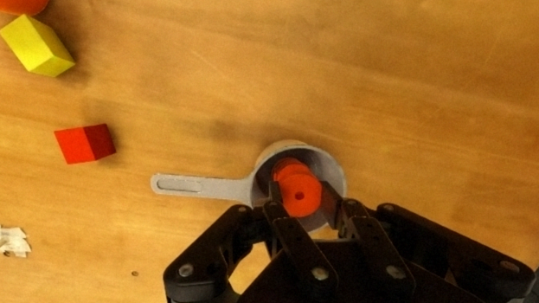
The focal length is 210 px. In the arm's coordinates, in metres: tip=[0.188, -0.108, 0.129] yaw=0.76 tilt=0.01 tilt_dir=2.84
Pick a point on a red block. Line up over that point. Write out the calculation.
Red block: at (99, 146)
Spot straight below the gripper: (290, 176)
Offset right in the picture ~ -0.189 m
Offset up in the picture ~ 0.028 m
Picture right, in the arm's axes = (cos(yaw), sin(yaw)) = (cos(0.76), sin(0.76)) = (0.725, 0.689)
Picture up, in the arm's axes = (-sin(yaw), cos(yaw)) = (-0.689, 0.725)
Move = offset right * picture right + offset up * picture up = -0.189 * (0.725, 0.689) + 0.028 * (-0.689, 0.725) = (-0.156, -0.110) m
Target = tip + move = (0.188, -0.108) + (-0.156, -0.110) = (0.032, -0.218) m
Distance to move = sqrt((-0.156)**2 + (-0.110)**2) = 0.191 m
Lined up before the move (within 0.02 m)? 0.191 >= 0.02, so no
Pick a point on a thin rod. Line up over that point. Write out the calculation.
Thin rod: at (1, 240)
Spot straight below the gripper: (290, 176)
Offset right in the picture ~ -0.339 m
Offset up in the picture ~ -0.089 m
Picture right, in the arm's axes = (cos(yaw), sin(yaw)) = (cos(0.76), sin(0.76)) = (0.725, 0.689)
Picture up, in the arm's axes = (-sin(yaw), cos(yaw)) = (-0.689, 0.725)
Move = offset right * picture right + offset up * picture up = -0.339 * (0.725, 0.689) + (-0.089) * (-0.689, 0.725) = (-0.184, -0.298) m
Target = tip + move = (0.188, -0.108) + (-0.184, -0.298) = (0.004, -0.406) m
Distance to move = sqrt((-0.184)**2 + (-0.298)**2) = 0.350 m
Lined up before the move (within 0.02 m)? 0.350 >= 0.02, so no
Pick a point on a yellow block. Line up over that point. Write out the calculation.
Yellow block: at (26, 43)
Spot straight below the gripper: (290, 176)
Offset right in the picture ~ -0.224 m
Offset up in the picture ~ 0.117 m
Picture right, in the arm's axes = (cos(yaw), sin(yaw)) = (cos(0.76), sin(0.76)) = (0.725, 0.689)
Picture up, in the arm's axes = (-sin(yaw), cos(yaw)) = (-0.689, 0.725)
Move = offset right * picture right + offset up * picture up = -0.224 * (0.725, 0.689) + 0.117 * (-0.689, 0.725) = (-0.243, -0.070) m
Target = tip + move = (0.188, -0.108) + (-0.243, -0.070) = (-0.055, -0.178) m
Distance to move = sqrt((-0.243)**2 + (-0.070)**2) = 0.253 m
Lined up before the move (within 0.02 m)? 0.253 >= 0.02, so no
